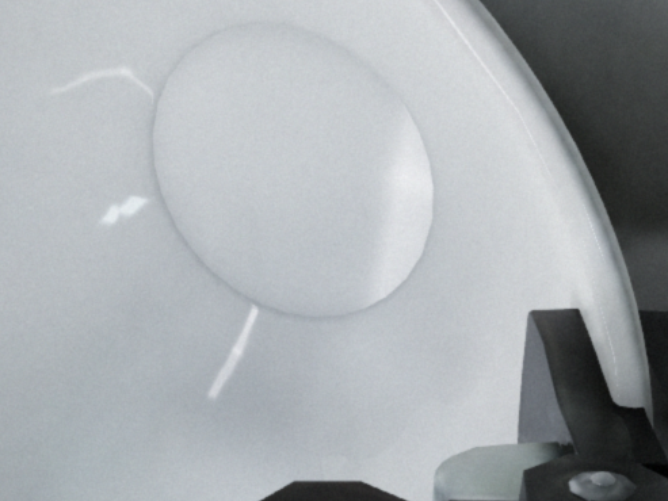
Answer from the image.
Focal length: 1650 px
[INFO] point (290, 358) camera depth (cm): 22
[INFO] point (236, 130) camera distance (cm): 22
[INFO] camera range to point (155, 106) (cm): 22
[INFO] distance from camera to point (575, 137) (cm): 20
